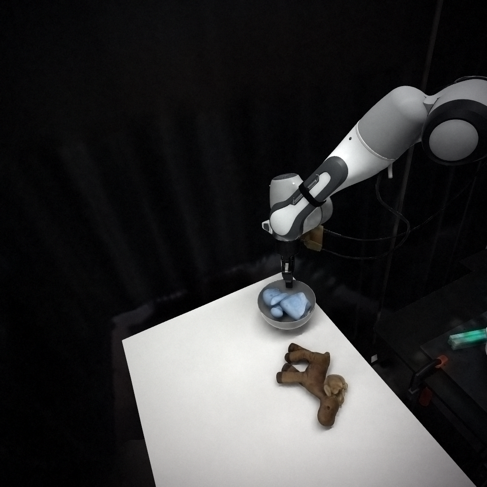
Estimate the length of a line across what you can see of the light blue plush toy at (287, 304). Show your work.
Physical size ≈ 13.7 cm
Edges: (263, 301), (310, 308)
Size in the image = √((310 - 263)² + (308 - 301)²) = 48 px
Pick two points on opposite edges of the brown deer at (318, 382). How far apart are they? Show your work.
Physical size ≈ 18.6 cm
Edges: (287, 352), (341, 404)
Size in the image = √((341 - 287)² + (404 - 352)²) = 75 px
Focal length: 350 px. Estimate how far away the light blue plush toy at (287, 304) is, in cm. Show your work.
Distance = focal length · physical size / size in the image = 350 · 13.7 / 48 = 99.9 cm
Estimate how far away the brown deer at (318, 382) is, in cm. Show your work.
Distance = focal length · physical size / size in the image = 350 · 18.6 / 75 = 86.8 cm
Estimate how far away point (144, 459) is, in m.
1.757
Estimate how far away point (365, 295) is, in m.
1.915
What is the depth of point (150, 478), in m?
1.688
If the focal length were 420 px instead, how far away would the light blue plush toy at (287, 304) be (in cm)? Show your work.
Distance = focal length · physical size / size in the image = 420 · 13.7 / 48 = 119.9 cm
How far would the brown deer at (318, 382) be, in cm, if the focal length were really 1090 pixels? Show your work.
Distance = focal length · physical size / size in the image = 1090 · 18.6 / 75 = 270.3 cm
